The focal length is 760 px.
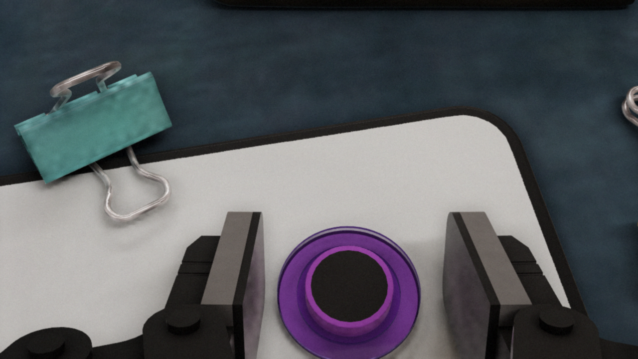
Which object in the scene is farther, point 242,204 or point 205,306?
point 242,204

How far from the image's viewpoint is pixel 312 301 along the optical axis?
0.154m

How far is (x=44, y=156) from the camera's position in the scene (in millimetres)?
169

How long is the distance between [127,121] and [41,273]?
39mm

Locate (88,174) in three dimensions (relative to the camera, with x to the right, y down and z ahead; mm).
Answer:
(-54, -1, 177)

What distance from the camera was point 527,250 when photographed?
0.144 m

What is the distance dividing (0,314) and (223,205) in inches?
2.06

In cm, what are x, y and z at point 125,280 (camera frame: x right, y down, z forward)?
(-4.2, 2.2, 16.4)

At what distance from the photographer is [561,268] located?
0.165 m

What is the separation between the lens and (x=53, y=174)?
0.170 m

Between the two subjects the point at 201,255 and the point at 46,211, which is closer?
the point at 201,255

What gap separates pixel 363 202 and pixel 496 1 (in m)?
0.073

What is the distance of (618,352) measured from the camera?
0.375 feet

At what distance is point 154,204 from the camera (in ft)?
0.549

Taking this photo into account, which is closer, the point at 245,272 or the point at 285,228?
the point at 245,272

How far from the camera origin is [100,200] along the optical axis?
174 millimetres

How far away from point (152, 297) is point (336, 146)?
5.5 cm
